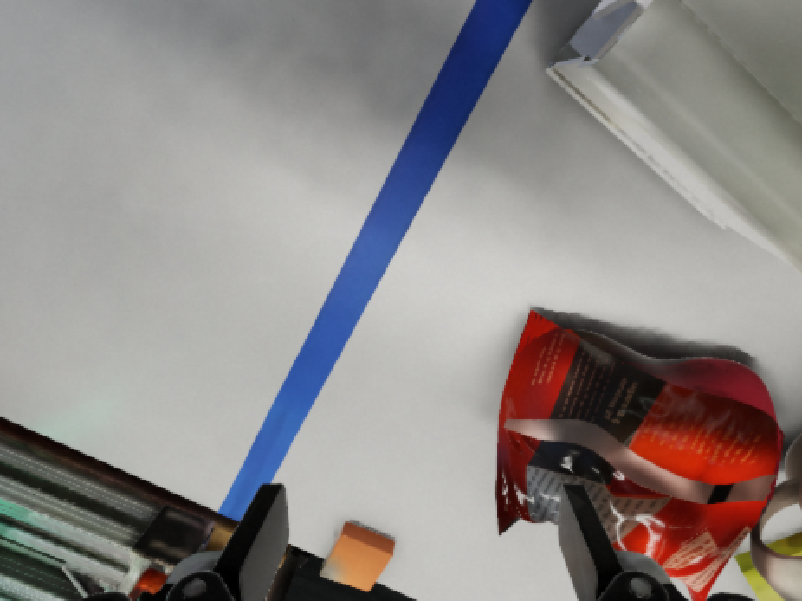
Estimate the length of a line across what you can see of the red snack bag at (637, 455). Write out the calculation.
Real size ≈ 15.2 cm
Endpoints: (499, 409), (770, 499)
Size in pixels = √((770 - 499)² + (499 - 409)²) = 286 px
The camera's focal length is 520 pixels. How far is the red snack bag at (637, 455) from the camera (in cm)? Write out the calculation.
Distance from the camera = focal length · real size / size in pixels = 520 · 15.2 / 286 = 27.6 cm
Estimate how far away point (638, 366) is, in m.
0.281
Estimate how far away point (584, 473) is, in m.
0.267
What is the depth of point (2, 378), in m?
0.352
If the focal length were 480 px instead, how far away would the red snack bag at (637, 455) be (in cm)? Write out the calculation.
Distance from the camera = focal length · real size / size in pixels = 480 · 15.2 / 286 = 25.5 cm
